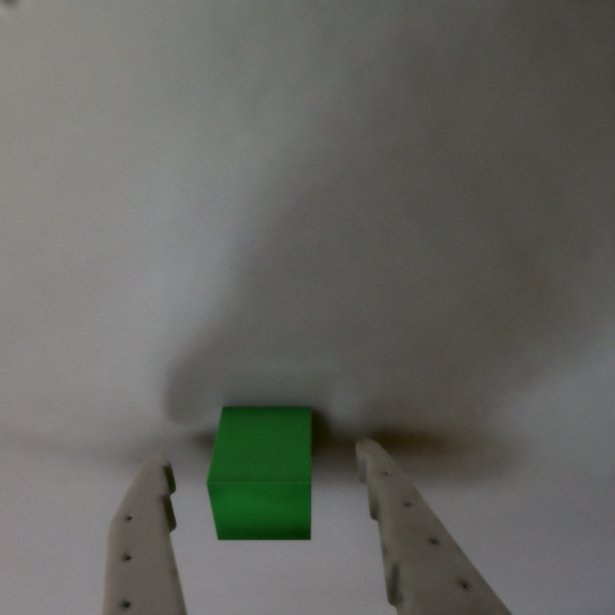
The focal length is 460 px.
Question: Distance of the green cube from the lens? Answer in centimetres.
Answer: ~11.9 centimeters.

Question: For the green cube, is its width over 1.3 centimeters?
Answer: Yes.

